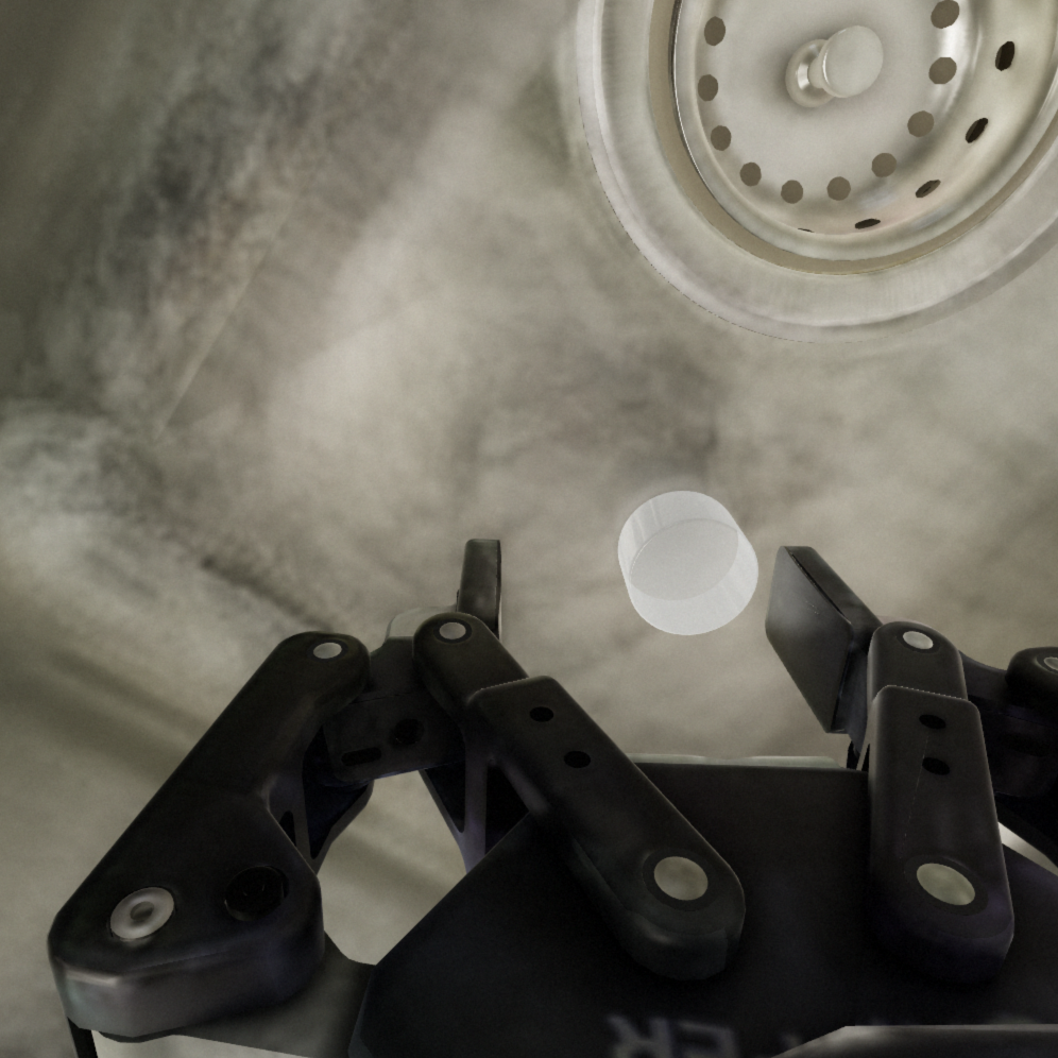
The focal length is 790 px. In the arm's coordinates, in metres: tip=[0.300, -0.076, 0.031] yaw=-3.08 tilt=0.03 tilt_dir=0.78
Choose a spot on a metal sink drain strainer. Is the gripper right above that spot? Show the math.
Metal sink drain strainer: at (853, 39)
Where the gripper would land: (619, 528)
Gap right in the image: about 0.039 m
Gap up in the image: about 0.106 m
Image right, in the arm's axes = (cos(yaw), sin(yaw)) = (cos(-3.08), sin(-3.08)) = (-0.998, -0.062)
Image up, in the arm's axes = (-sin(yaw), cos(yaw)) = (0.062, -0.998)
Move = gap right * image right + gap up * image up = 0.039 * (-0.998, -0.062) + 0.106 * (0.062, -0.998) = (-0.032, -0.108) m
Target = tip + move = (0.300, -0.076) + (-0.032, -0.108) = (0.268, -0.184) m
Length of the move = sqrt((-0.032)^2 + (-0.108)^2) = 0.113 m
Lined up (within 0.02 m)? 0.113 >= 0.02, so no
